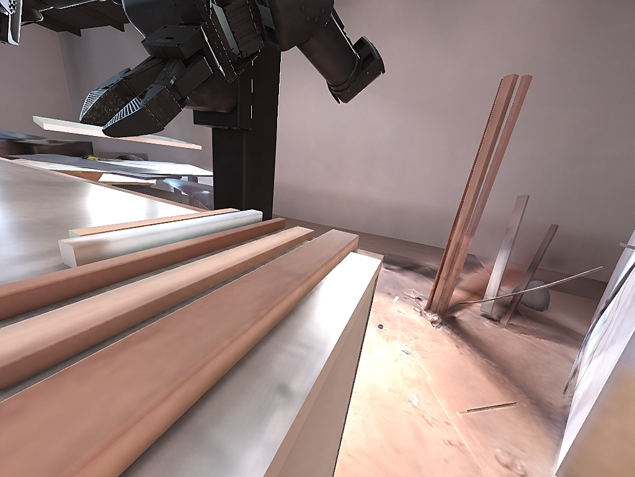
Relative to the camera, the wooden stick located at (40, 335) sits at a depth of 9.4 centimetres.
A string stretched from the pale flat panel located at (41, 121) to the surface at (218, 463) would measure 31.5 centimetres.
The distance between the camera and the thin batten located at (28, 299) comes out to 11.6 centimetres.
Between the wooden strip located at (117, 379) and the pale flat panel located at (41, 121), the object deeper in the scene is the pale flat panel.
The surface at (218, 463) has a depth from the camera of 7.0 centimetres.
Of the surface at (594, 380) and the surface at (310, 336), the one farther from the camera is the surface at (594, 380).
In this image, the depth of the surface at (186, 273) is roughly 15.6 centimetres.
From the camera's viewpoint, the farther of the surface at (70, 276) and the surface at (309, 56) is the surface at (309, 56).
